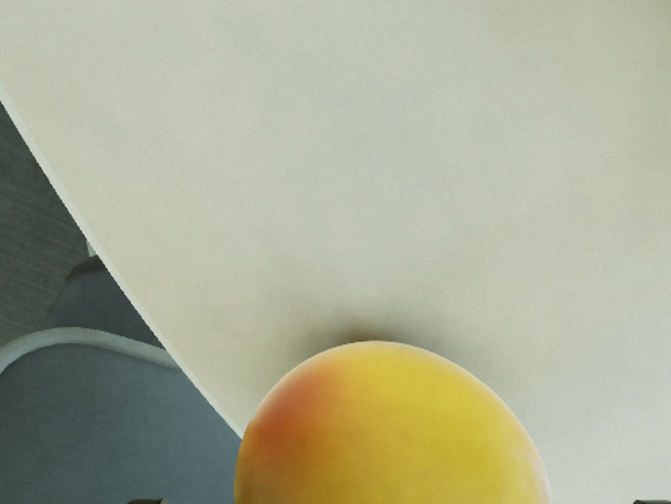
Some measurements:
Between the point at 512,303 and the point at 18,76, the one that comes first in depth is the point at 18,76.
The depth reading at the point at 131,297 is 11.9 centimeters.
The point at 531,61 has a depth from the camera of 8.4 centimeters.
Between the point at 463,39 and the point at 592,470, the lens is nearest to the point at 463,39.
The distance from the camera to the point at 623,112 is 8.9 centimeters.
